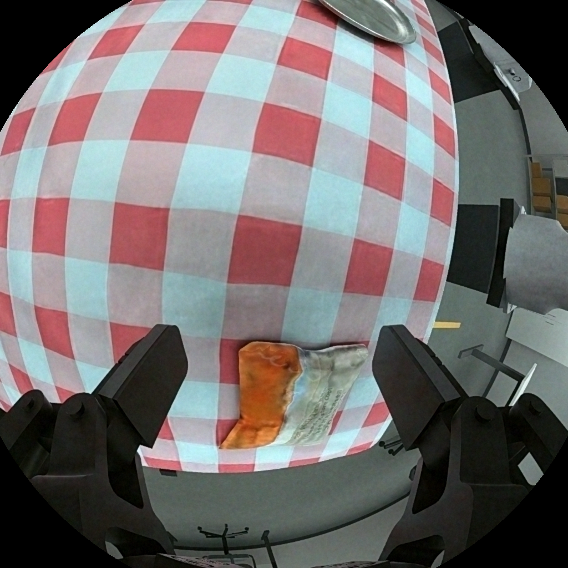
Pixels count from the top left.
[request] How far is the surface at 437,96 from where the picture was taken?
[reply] Roughly 14.2cm.
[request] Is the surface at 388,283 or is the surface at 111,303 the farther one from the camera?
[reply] The surface at 388,283 is the farther one.
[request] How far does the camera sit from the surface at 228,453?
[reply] It's roughly 17.1cm from the lens.
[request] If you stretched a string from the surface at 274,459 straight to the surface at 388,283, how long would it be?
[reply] The distance is about 21.5cm.
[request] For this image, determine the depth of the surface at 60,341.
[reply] About 10.6cm.
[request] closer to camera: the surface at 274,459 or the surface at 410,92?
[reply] Should be the surface at 410,92.
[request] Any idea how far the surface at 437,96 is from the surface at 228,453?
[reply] My estimate is 44.4cm.
